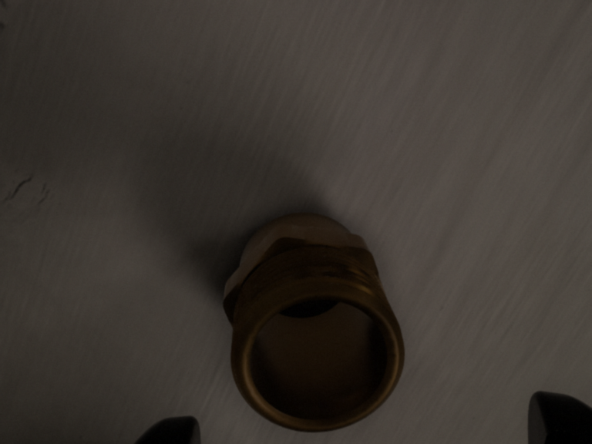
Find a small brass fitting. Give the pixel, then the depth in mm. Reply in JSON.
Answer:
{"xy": [347, 344], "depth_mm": 97}

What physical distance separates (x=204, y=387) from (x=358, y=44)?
0.073m

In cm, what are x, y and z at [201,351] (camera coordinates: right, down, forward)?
(-1.9, 2.6, 11.4)

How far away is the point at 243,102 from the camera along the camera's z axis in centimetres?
9.9

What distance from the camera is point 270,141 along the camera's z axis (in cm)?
10.1

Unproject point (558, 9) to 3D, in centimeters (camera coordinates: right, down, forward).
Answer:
(4.5, -3.6, 9.7)

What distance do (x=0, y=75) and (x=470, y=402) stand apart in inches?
4.33

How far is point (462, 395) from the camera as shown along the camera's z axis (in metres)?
0.121

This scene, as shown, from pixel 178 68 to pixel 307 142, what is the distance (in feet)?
0.083

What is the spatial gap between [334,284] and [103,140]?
50mm

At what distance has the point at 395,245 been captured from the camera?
4.29 inches

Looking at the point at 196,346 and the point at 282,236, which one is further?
the point at 196,346

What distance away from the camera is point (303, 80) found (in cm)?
9.8

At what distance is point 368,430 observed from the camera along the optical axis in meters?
0.122

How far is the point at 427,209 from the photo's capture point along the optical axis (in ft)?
0.351

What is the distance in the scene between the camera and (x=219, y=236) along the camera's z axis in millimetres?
106

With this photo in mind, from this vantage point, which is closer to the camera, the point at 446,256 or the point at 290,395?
the point at 290,395
